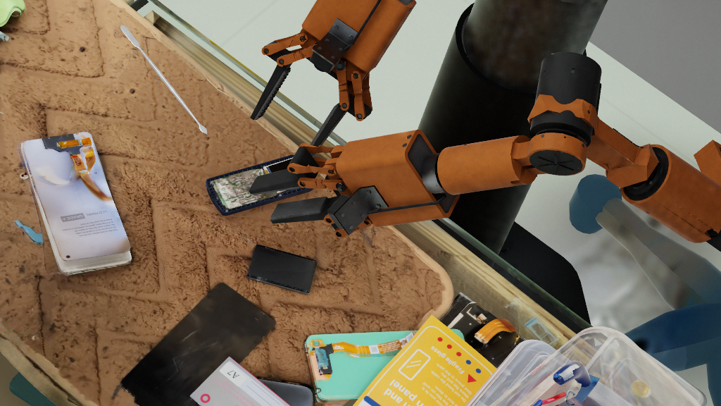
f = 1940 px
Where along the depth axis is the silver metal spudger located at (201, 128), counting from the camera? I need it in feet. 7 ft.
distance from camera to the dark blue phone chassis located at (244, 208)? I need it in feet. 7 ft.
Estimate the distance between the camera and the surface at (490, 228). I need it in feet. 8 ft.
what depth is the small black battery located at (298, 272) at
I need it in feet. 7 ft.
Range to the white phone display located at (69, 192)? I need it in feet. 7 ft.
Less than 4.3 ft between the lens and the surface at (139, 96)? Write 1 for yes and 0 for no. 0
How far is the surface at (99, 194) from where the picture was taken? I need it in feet. 7 ft.
Let me know whether the surface at (293, 205) is farther from the camera than 4 ft. Write 1 for yes and 0 for no. 1
